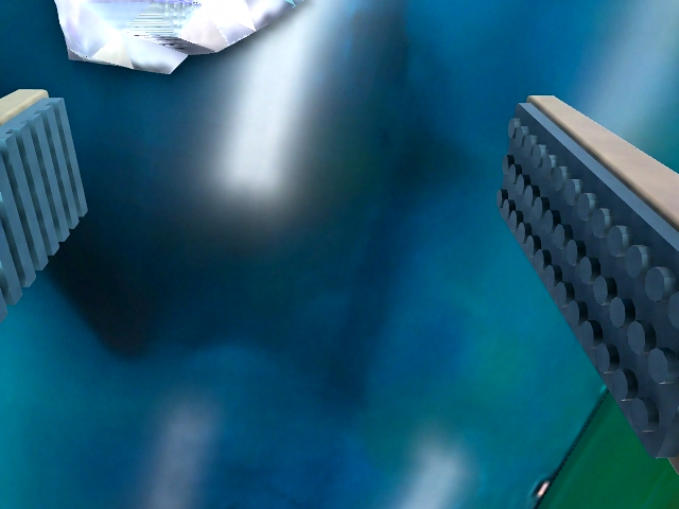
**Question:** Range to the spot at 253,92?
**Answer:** 15.5 centimeters.

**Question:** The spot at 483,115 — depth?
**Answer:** About 16.3 centimeters.

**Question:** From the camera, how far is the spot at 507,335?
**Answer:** 19.6 centimeters or so.

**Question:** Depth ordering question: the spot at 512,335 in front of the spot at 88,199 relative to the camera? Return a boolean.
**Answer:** False

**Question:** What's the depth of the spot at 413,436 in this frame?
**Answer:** That's 21.3 centimeters.

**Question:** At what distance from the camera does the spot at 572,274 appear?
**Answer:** Maybe 7.2 centimeters.

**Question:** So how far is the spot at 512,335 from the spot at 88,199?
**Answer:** About 14.0 centimeters.

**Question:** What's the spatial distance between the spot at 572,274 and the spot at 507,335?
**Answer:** Roughly 13.0 centimeters in a straight line.

